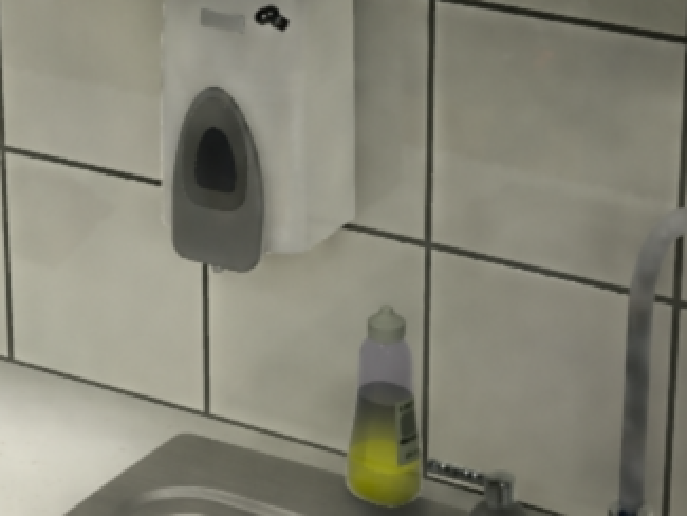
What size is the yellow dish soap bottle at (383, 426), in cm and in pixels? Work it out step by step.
True size ≈ 13.0 cm
Endpoints: (383, 345), (383, 505)
Size in the image = 505 - 345 = 160 px
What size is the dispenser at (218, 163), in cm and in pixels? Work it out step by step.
True size ≈ 14.7 cm
Endpoints: (218, 87), (218, 272)
Size in the image = 272 - 87 = 185 px
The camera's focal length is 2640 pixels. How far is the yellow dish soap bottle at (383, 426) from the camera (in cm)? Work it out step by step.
Distance from the camera = focal length · true size / size in the image = 2640 · 13.0 / 160 = 214.5 cm
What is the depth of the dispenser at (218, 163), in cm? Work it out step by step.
Distance from the camera = focal length · true size / size in the image = 2640 · 14.7 / 185 = 209.8 cm
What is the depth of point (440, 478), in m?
2.095
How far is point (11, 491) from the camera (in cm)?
210.5
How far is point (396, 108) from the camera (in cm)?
201.6
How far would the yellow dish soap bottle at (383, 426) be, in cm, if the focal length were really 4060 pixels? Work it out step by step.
Distance from the camera = focal length · true size / size in the image = 4060 · 13.0 / 160 = 329.9 cm
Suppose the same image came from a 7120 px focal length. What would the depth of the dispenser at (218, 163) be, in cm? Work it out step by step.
Distance from the camera = focal length · true size / size in the image = 7120 · 14.7 / 185 = 565.8 cm
